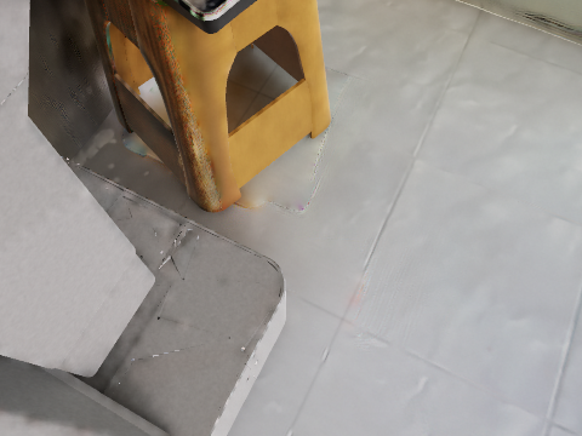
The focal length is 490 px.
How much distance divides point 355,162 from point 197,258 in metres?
0.48

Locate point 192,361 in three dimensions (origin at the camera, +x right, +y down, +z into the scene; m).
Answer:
(-0.137, 0.198, 0.667)

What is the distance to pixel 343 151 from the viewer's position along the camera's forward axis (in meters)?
1.08

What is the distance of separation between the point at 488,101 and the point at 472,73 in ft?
0.28

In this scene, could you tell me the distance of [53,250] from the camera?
1.361 ft

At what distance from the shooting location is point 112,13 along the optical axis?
74.4 centimetres

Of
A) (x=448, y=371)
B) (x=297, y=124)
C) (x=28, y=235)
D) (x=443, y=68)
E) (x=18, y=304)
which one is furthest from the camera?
(x=443, y=68)

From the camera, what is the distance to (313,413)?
85.9 centimetres

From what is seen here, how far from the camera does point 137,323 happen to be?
2.264ft

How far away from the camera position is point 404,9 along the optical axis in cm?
126.2

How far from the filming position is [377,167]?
106.7 centimetres

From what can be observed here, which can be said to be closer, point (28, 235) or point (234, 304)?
point (28, 235)

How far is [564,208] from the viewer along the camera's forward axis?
103.2 centimetres

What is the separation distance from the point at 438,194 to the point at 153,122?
602 millimetres

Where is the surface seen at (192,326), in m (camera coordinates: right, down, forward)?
(-0.141, 0.154, 0.687)

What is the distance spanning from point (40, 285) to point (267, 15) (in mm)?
522

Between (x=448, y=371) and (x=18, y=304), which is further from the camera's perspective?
(x=448, y=371)
